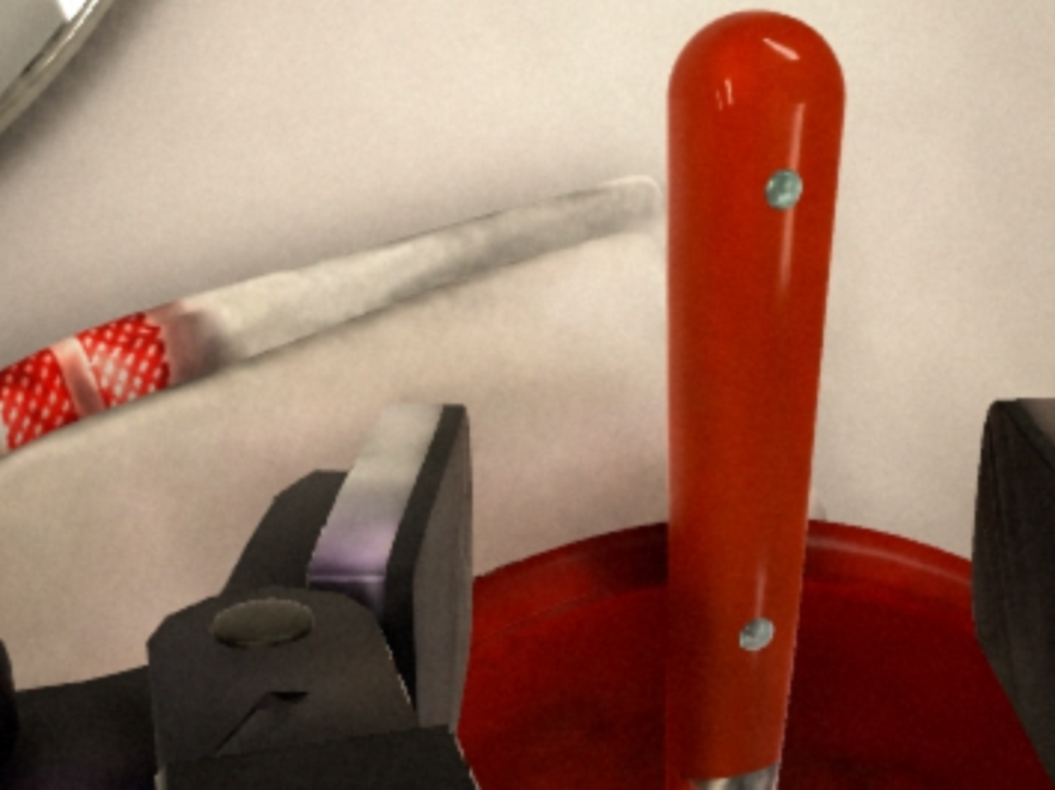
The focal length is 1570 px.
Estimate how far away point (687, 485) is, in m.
0.164
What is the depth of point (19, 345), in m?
0.226
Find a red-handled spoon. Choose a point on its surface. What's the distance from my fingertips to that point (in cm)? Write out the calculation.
Where the fingertips would meet: pixel (724, 491), depth ≈ 13.3 cm
Red-handled spoon: pixel (744, 438), depth ≈ 16.0 cm
Ahead = object depth − fingertip depth = 16.0 − 13.3 = 2.7 cm
Right of the fingertips ≈ 0.4 cm
Down from the fingertips ≈ -0.3 cm
Total distance = √(ahead² + right² + down²) = √(2.7² + 0.4² + (-0.3)²) = 2.7 cm
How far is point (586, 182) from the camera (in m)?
0.261
